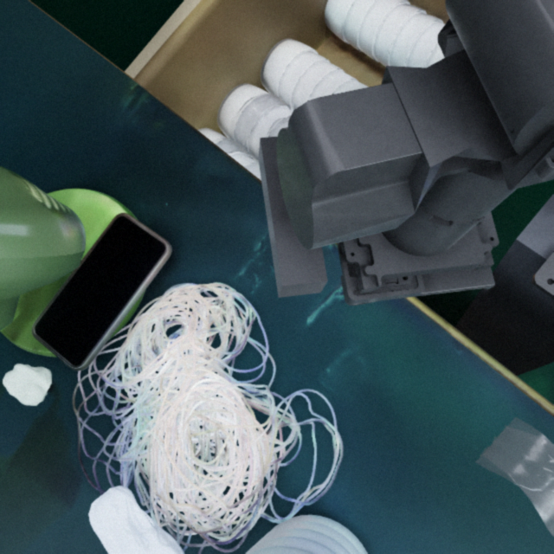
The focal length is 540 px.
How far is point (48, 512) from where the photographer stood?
56.3cm

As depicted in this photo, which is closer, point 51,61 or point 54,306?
point 54,306

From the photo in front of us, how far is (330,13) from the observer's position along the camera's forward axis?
3.443 feet

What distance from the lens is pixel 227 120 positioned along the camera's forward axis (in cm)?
100.4

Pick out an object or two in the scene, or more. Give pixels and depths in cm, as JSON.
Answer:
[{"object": "plastic-wrapped cylinder", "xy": [243, 127], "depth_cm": 98.2}, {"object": "black phone", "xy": [93, 281], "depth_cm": 59.0}]

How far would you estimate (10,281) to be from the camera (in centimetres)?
36.6

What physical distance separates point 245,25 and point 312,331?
61.7cm

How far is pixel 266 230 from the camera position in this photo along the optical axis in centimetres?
59.8

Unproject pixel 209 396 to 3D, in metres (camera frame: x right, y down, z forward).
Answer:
(-0.066, 0.118, 0.535)

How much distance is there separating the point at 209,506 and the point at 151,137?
0.426 metres

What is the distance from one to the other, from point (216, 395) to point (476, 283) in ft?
1.002

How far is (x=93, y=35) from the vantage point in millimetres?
1687

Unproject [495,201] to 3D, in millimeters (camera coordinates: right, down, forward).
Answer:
(105, -36, 259)

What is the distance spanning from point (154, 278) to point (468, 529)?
0.403 meters

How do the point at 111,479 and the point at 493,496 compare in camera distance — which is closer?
the point at 493,496

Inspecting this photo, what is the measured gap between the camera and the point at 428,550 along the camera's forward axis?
48.6 centimetres

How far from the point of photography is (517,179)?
21.0 cm
